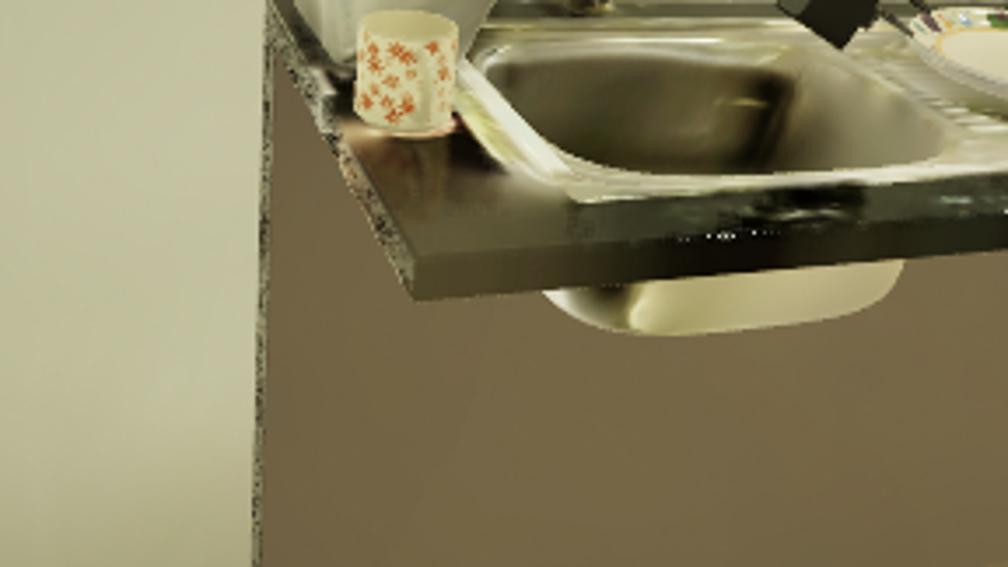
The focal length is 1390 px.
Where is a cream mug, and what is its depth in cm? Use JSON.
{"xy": [393, 78], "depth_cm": 110.9}
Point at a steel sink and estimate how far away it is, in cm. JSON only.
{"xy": [582, 106], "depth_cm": 148.1}
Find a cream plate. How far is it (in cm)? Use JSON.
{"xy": [964, 43], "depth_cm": 155.9}
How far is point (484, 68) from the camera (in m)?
1.362
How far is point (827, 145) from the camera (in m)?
1.496
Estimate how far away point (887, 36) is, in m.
1.608
